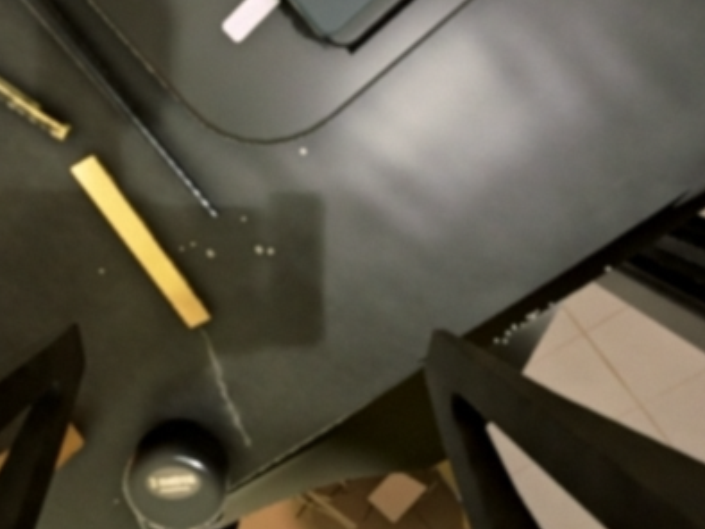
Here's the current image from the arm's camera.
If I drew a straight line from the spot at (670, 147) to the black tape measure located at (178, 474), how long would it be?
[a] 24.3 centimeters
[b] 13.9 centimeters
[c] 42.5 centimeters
[a] 24.3 centimeters

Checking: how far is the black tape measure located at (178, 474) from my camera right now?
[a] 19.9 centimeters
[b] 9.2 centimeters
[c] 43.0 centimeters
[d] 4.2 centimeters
[a] 19.9 centimeters

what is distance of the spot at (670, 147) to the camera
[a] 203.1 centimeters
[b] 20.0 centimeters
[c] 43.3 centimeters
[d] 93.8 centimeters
[b] 20.0 centimeters

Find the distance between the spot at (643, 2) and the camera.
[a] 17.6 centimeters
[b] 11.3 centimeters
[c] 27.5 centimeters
[a] 17.6 centimeters

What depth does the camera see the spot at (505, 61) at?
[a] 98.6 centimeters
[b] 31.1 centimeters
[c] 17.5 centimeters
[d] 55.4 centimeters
[c] 17.5 centimeters

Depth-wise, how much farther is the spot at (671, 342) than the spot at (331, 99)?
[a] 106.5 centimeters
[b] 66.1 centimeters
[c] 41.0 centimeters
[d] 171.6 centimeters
[a] 106.5 centimeters

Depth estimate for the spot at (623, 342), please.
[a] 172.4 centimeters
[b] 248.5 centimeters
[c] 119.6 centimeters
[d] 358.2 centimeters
[c] 119.6 centimeters

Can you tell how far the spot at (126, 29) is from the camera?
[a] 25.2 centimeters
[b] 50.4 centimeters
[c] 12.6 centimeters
[c] 12.6 centimeters

